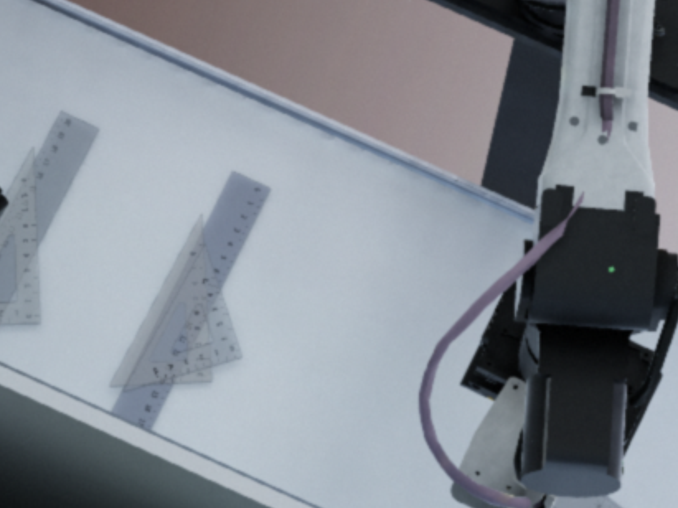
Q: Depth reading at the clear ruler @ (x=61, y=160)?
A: Approx. 3.18 meters.
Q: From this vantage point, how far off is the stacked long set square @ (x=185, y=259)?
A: Approx. 3.17 meters.
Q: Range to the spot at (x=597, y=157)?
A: Approx. 2.75 meters.
